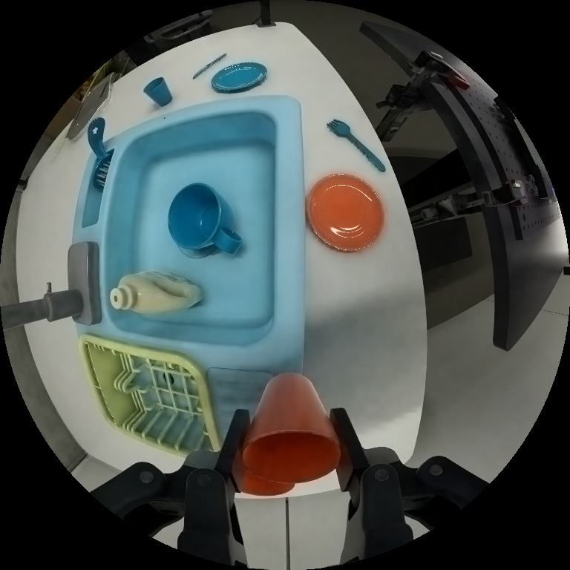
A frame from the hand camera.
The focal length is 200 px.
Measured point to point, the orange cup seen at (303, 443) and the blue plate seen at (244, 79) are 457 millimetres apart.
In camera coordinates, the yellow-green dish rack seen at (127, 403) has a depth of 170 millimetres.
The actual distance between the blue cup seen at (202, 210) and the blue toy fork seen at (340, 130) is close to 214 millimetres.
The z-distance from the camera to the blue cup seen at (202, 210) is 184 millimetres.
